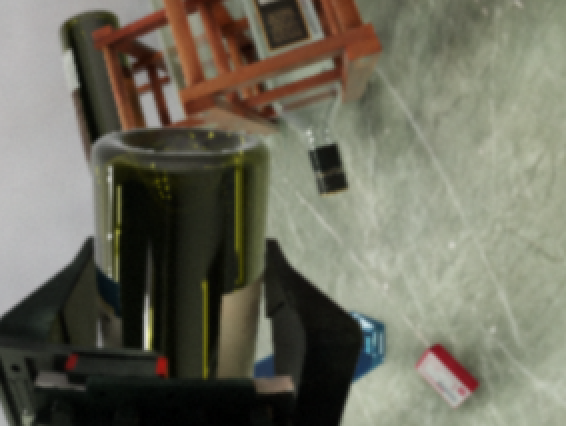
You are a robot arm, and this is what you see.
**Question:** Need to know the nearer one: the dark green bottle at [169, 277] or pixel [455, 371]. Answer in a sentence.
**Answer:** Between the dark green bottle at [169, 277] and pixel [455, 371], the one that comes first in depth is the dark green bottle at [169, 277].

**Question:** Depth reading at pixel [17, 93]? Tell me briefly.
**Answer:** Measured from the camera, pixel [17, 93] is 534 mm away.

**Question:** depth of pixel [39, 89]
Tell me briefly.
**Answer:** Pixel [39, 89] is at a depth of 553 mm.

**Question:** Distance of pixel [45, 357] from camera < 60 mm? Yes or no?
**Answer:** No

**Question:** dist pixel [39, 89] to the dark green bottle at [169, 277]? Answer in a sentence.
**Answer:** A string stretched from pixel [39, 89] to the dark green bottle at [169, 277] would measure 538 mm.

